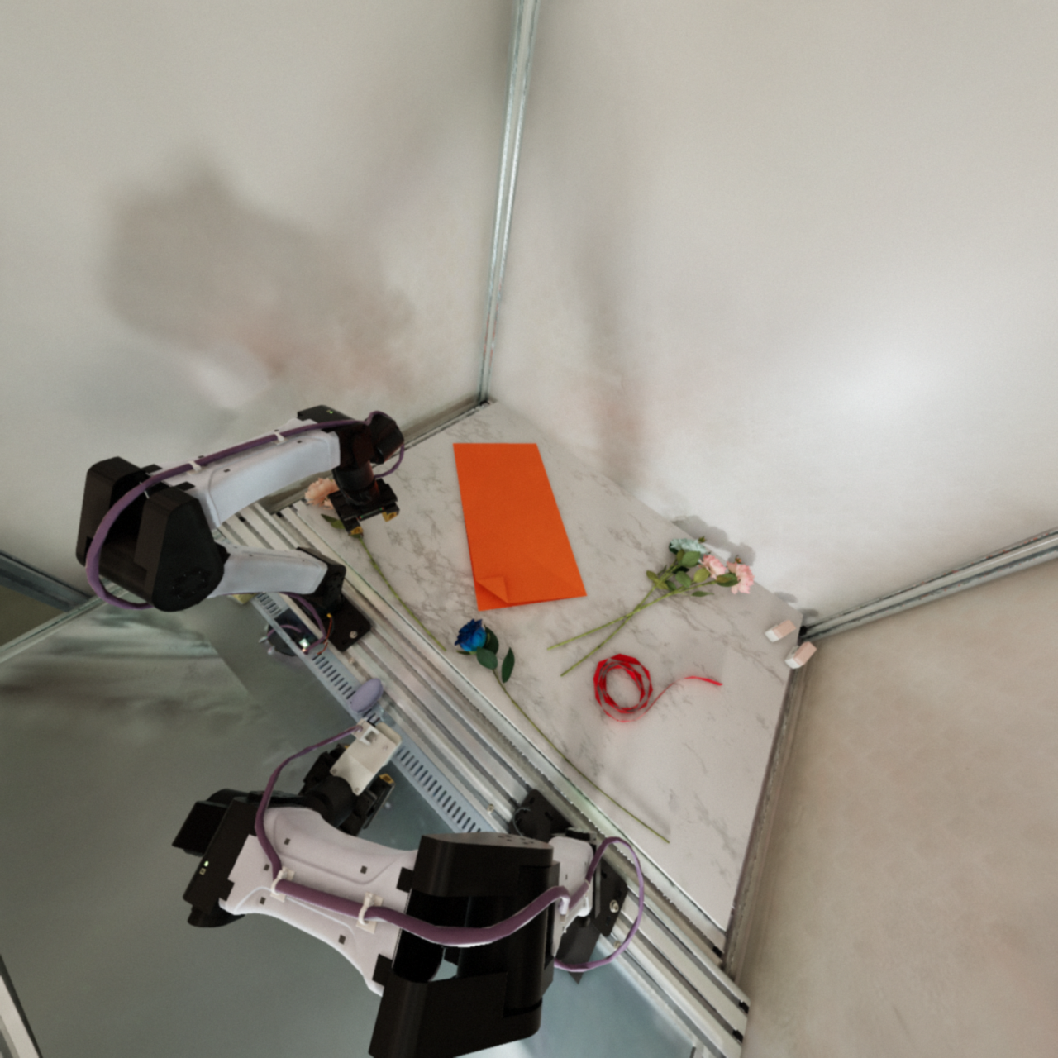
1. Check whether the width of the orange wrapping paper is under 12 cm. Return a boolean.
false
2. Report the point-to-point distance between the light blue flower located at x=690, y=555 and the orange wrapping paper located at x=535, y=555. Answer in cm.
40.2
3. Which is the more distant of the dark blue rose located at x=488, y=640 and the pink flowers located at x=732, y=579?
pink flowers
